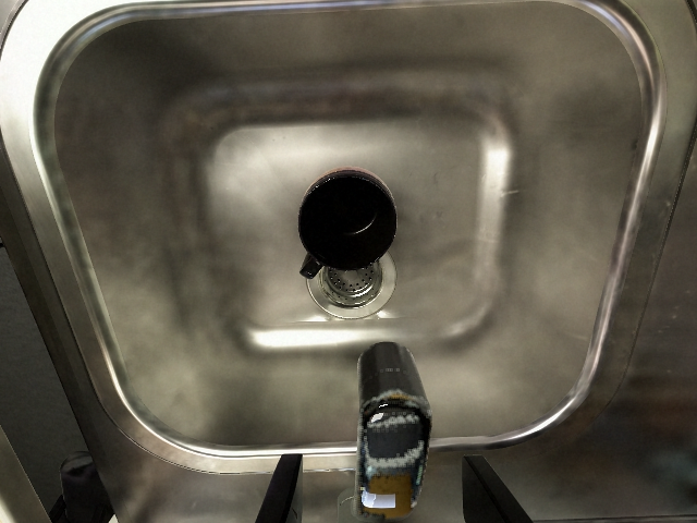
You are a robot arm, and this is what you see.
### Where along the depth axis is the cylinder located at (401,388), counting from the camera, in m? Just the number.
0.092

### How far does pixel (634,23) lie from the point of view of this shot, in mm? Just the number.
176

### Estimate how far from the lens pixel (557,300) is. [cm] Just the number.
28.8

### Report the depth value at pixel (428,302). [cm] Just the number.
39.5

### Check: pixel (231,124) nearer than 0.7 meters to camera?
yep

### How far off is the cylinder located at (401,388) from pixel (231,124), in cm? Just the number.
33.3

